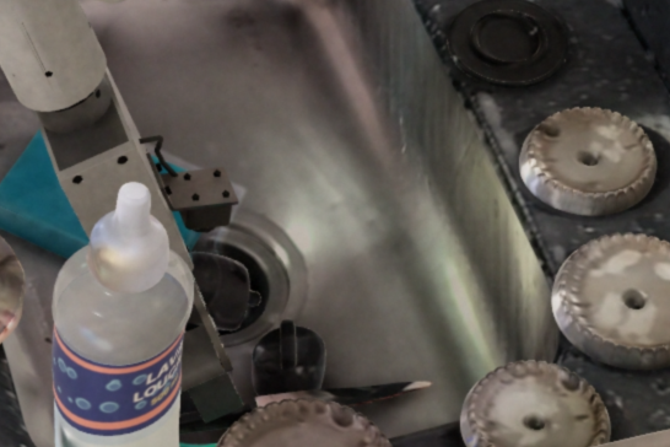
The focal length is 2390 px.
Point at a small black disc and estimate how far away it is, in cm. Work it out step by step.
Pixel: (501, 50)
Opposite edges: (448, 42), (568, 42)
Size in pixels = 568 - 448 = 120 px
Actual size ~ 6.7 cm
Depth = focal length * actual size / size in pixels = 2390 * 6.7 / 120 = 133.4 cm
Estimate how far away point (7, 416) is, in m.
1.177
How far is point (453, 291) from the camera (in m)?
1.367
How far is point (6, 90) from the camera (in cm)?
148.7
